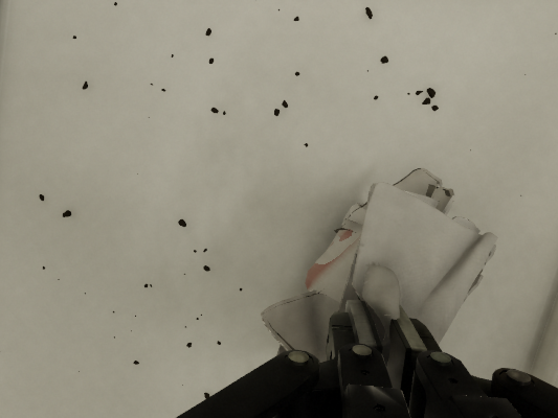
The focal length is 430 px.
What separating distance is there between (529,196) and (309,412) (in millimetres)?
269

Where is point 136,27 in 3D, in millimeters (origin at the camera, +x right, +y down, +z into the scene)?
(-90, -115, 268)

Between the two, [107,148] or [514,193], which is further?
[514,193]

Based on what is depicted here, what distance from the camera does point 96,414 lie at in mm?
314

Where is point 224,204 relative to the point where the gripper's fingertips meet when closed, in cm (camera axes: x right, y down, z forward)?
(-7.2, -4.9, 12.8)

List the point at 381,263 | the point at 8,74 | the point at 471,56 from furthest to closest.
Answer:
the point at 471,56 → the point at 8,74 → the point at 381,263

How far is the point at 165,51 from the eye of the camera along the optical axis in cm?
27.2

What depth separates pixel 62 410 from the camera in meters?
0.311

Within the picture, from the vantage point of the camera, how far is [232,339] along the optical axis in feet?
1.023

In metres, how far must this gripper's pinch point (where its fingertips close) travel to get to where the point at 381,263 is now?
0.025

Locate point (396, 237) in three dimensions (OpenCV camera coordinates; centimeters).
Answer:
(4.7, 1.2, 17.5)

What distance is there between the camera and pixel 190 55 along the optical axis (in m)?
0.274

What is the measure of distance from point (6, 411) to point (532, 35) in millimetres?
454

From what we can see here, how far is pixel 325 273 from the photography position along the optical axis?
0.245m

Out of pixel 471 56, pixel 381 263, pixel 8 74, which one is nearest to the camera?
pixel 381 263

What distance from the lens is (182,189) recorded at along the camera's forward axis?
28.9cm

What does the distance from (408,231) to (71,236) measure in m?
0.225

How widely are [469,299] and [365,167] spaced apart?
12.8 cm

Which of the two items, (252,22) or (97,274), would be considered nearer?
(252,22)

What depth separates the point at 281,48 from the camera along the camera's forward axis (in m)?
0.278

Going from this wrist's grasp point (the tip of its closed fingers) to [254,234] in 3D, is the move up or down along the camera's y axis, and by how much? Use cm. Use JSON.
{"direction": "up", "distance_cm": 2.7}

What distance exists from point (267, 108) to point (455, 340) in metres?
0.222

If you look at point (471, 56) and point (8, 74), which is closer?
point (8, 74)

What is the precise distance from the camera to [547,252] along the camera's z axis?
0.319 metres

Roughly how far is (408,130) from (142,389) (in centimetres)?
26.7

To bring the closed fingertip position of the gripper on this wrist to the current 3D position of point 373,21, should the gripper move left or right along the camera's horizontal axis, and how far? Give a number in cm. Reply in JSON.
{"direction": "right", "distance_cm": 2.6}

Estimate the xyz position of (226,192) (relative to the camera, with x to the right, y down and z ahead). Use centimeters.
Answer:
(-3.6, -1.1, 29.2)
